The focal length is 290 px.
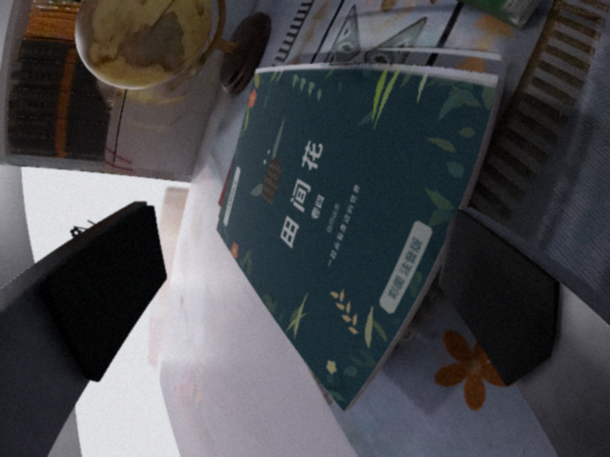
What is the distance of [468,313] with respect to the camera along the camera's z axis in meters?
0.061

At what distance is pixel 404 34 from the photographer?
0.526 ft

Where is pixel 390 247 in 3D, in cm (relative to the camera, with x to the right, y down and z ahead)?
(3.8, 0.8, 12.3)

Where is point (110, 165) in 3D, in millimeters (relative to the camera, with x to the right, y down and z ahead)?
(-388, -126, 472)

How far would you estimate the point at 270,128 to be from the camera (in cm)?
21.8

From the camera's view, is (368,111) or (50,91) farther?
(50,91)

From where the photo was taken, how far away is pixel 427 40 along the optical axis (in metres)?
0.146

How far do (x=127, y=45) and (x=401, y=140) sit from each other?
1.022 ft

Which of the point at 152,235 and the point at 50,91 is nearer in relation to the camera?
the point at 152,235

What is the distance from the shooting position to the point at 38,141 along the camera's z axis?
0.367 meters

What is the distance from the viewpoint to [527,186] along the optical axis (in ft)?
0.341

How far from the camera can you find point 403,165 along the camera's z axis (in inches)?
4.63

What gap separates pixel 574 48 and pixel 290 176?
0.621 feet

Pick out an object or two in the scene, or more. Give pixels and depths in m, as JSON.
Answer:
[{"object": "globe", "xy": [130, 33], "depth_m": 0.221}]

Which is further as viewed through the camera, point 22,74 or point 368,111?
point 22,74

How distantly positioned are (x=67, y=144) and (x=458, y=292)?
63.1cm

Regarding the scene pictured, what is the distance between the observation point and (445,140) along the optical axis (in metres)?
0.100

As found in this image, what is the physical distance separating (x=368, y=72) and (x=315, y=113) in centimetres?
4.7
